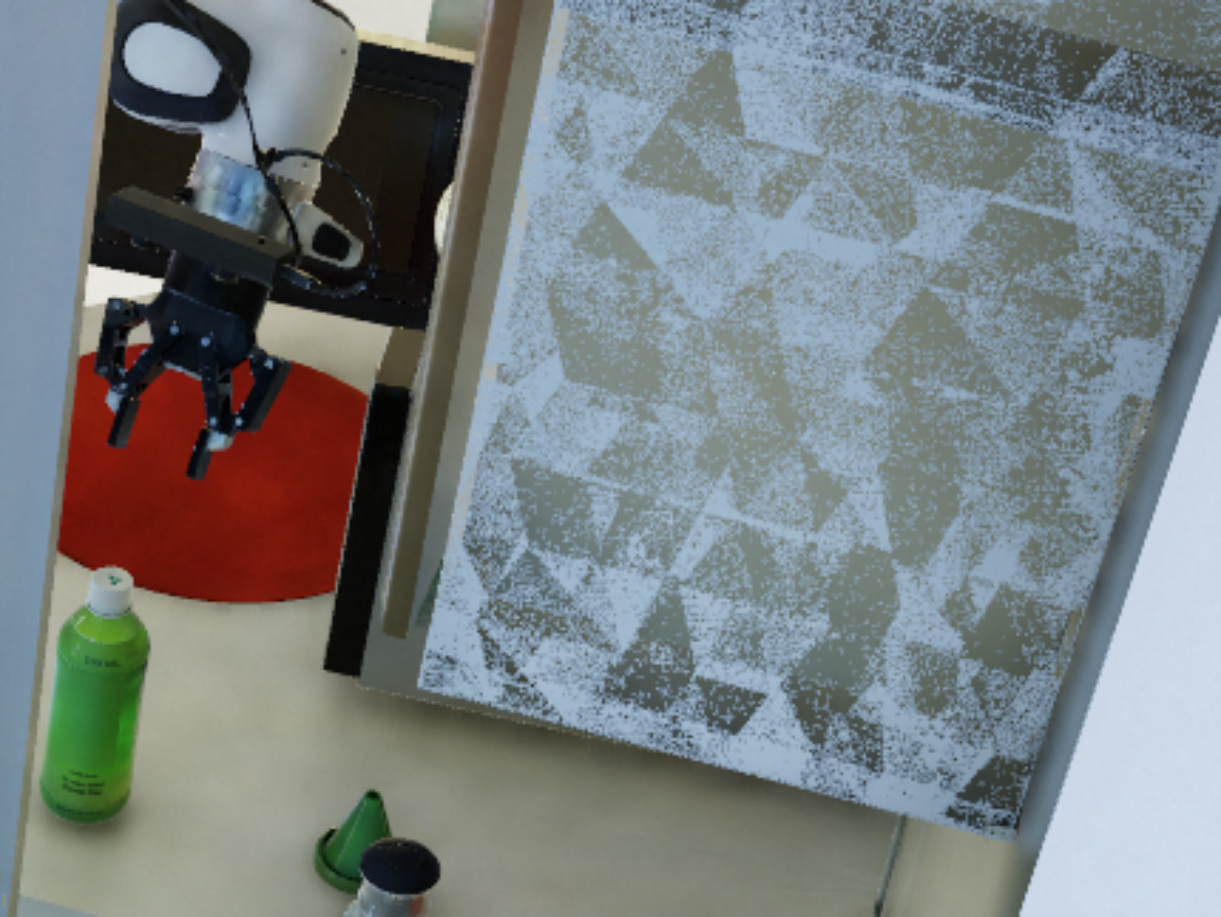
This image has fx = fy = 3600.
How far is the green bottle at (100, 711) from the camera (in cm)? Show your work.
Actual size ≈ 6.3 cm
Opposite edges: (51, 705), (138, 717)
Apparent size = √((138 − 51)² + (717 − 705)²) = 88 px
Distance = focal length × actual size ÷ apparent size = 3600 × 6.3 ÷ 88 = 257.7 cm
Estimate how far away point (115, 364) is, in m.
2.610
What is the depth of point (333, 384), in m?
3.173
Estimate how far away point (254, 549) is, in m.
2.955
